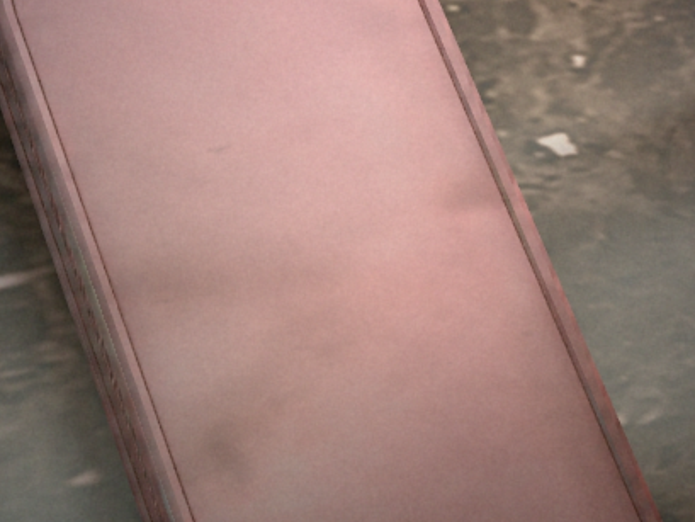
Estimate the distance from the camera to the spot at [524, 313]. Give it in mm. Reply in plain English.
The spot at [524, 313] sits about 833 mm away.
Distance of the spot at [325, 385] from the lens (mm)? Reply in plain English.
Around 817 mm.
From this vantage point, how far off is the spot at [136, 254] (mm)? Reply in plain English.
Approximately 833 mm.
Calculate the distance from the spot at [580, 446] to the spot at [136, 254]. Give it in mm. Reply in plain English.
Straight line: 94 mm.
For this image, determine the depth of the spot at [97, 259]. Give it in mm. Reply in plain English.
I'd say 832 mm.
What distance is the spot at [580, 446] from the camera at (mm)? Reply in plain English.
Somewhere near 814 mm.
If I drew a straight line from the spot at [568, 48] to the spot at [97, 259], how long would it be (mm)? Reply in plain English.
Best guess: 132 mm.
